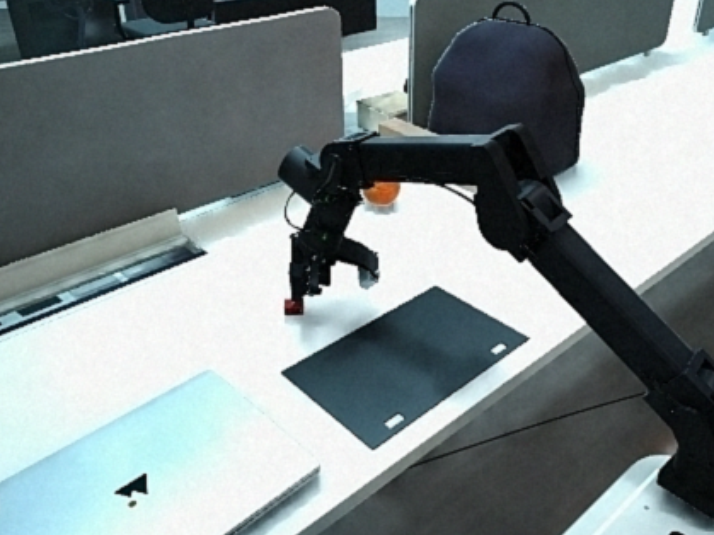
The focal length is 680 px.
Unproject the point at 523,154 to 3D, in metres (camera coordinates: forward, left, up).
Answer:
(0.738, -0.184, 0.125)

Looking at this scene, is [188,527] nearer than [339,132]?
Yes

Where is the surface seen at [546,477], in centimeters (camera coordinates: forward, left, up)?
(168.8, -46.9, -51.9)

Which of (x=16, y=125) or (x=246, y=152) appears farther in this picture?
(x=246, y=152)

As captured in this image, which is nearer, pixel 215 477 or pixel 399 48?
pixel 215 477

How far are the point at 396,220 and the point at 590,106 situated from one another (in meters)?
0.829

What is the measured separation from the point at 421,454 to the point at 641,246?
23.88 inches

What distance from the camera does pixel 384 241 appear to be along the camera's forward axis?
1216 mm

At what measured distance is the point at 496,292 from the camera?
1069 millimetres

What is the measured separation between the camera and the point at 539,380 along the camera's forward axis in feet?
6.501

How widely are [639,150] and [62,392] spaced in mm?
1275

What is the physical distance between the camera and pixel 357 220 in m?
1.283

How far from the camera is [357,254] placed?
38.55 inches

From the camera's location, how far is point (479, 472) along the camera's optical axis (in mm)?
1711

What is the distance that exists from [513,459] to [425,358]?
0.936m

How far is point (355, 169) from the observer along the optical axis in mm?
843

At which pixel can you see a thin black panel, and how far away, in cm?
[408, 343], 96.5 cm

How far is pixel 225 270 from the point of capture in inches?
45.36
